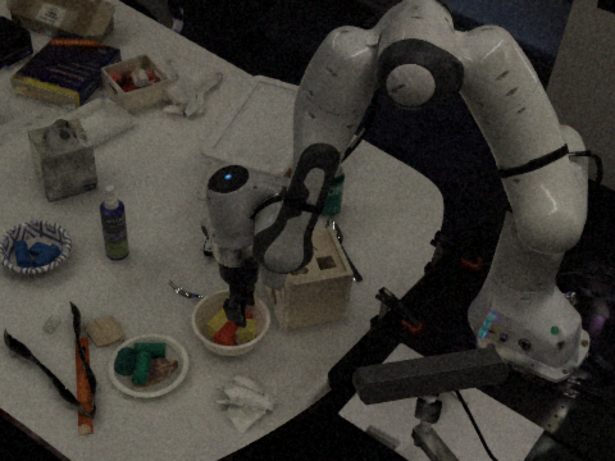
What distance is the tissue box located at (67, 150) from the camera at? The distance between the lens and the tissue box located at (67, 150) is 2.1 meters.
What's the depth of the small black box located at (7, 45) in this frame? As far as I can tell, the small black box located at (7, 45) is 2.5 meters from the camera.
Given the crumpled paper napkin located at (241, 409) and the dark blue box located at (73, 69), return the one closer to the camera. Measured from the camera, the closer of the crumpled paper napkin located at (241, 409) and the dark blue box located at (73, 69) is the crumpled paper napkin.
